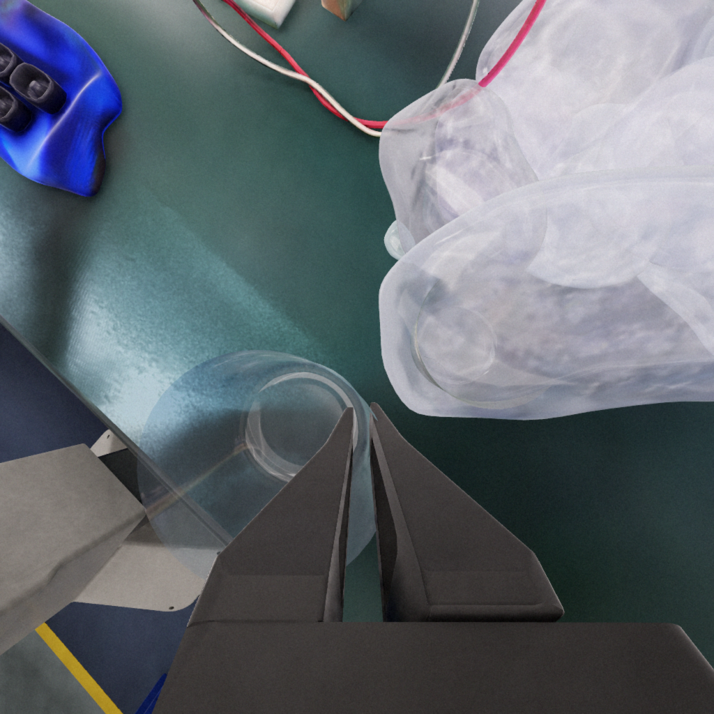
Q1. Depth check: is the translucent bag seen at [459, 337] in front of the white cable seen at [344, 113] from the camera's point of view?
A1. yes

Q2. What distance is the red cable seen at [537, 8] from the camera at in centimeters? A rough figure will do. Spell it out.
A2. fourteen centimetres

Q3. Of the two, the spot at pixel [41, 581] and the spot at pixel [376, 137], which is closest to the camera?
A3. the spot at pixel [376, 137]

Q4. Tell me how far into the scene the spot at pixel [15, 429] sits, measured from the camera. [centimeters] A rough figure will do. Spell it out.
A4. one hundred eight centimetres

Q5. Report the depth value at the spot at pixel [60, 579]. [centimeters] A rough figure will do. Spell it out.
A5. thirty-one centimetres

Q6. From this vantage point, how far off is the spot at pixel [21, 563] in centimeters? A rough figure will do. Spell it out.
A6. twenty-seven centimetres

Q7. What distance separates the spot at pixel [1, 508] from the camera in centimeters? A rough figure will do. Spell it out.
A7. twenty-nine centimetres

